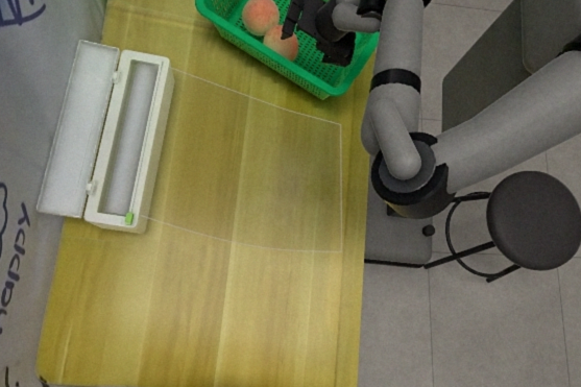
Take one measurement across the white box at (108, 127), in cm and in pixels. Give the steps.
Real size ≈ 34.6 cm
Edges: (89, 223), (125, 50)
Size in the image = √((125 − 89)² + (223 − 50)²) = 177 px
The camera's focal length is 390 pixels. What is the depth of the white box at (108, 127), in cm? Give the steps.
Depth = focal length × real size / size in the image = 390 × 34.6 / 177 = 76.2 cm
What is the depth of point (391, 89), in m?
0.474
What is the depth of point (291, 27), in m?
0.670
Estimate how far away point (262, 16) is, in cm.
82.6
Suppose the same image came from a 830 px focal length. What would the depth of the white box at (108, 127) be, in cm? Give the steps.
Depth = focal length × real size / size in the image = 830 × 34.6 / 177 = 162.2 cm
